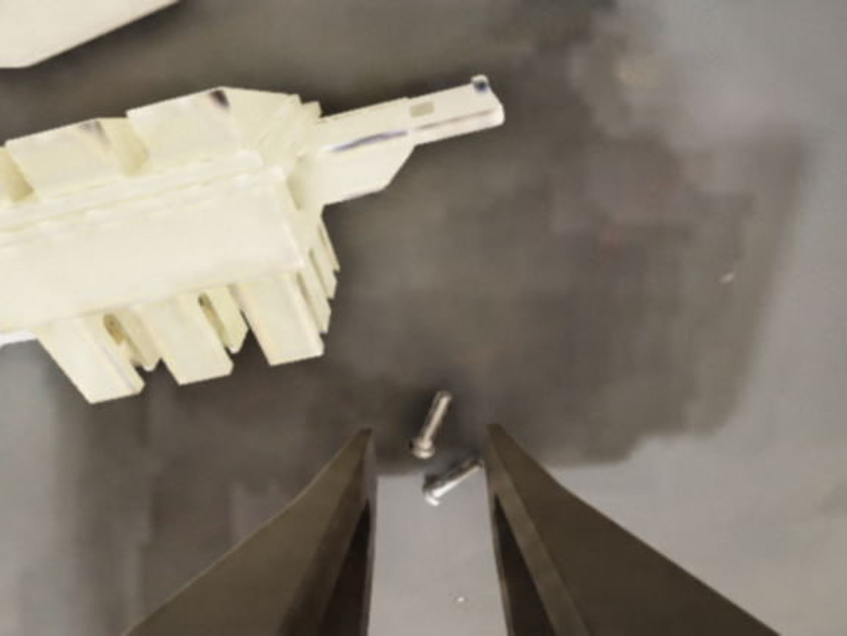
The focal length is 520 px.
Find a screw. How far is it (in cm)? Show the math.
Location: (424, 449)
Endpoints: (417, 456), (449, 393)
Apparent size = √((449 − 417)² + (456 − 393)²) = 71 px
True size ≈ 1.7 cm
Depth = focal length × true size / apparent size = 520 × 1.7 / 71 = 12.5 cm
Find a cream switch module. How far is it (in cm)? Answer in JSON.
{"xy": [237, 208], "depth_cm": 6.5}
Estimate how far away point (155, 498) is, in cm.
13.1
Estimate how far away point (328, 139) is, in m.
0.072
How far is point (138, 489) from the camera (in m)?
0.130
